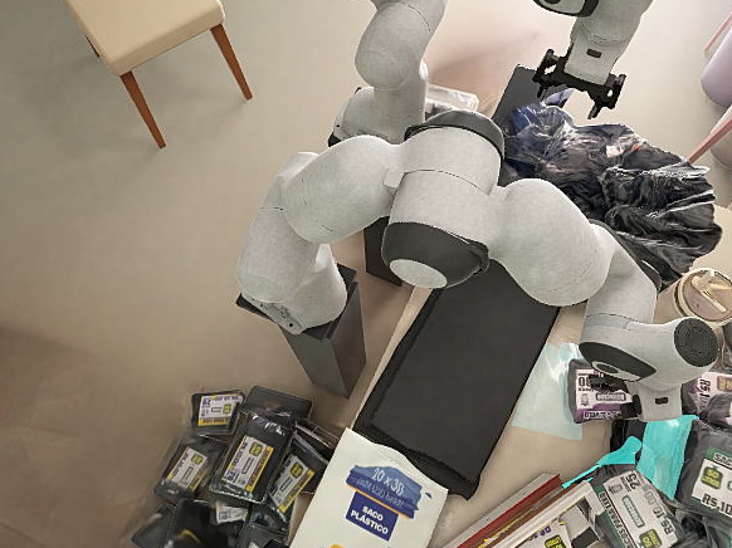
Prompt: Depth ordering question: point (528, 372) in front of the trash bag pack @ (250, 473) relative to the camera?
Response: yep

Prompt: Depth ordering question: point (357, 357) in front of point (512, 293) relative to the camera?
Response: nope

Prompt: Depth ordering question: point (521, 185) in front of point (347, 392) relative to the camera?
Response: yep

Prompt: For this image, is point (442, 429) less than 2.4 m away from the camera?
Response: yep

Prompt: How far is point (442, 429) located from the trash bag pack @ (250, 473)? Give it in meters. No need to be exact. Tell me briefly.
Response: The real-world distance between point (442, 429) and the trash bag pack @ (250, 473) is approximately 0.77 m.

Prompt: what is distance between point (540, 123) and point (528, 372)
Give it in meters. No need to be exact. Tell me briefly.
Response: From point (540, 123) to point (528, 372) it is 0.51 m.

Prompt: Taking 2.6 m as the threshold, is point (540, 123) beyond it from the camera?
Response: nope

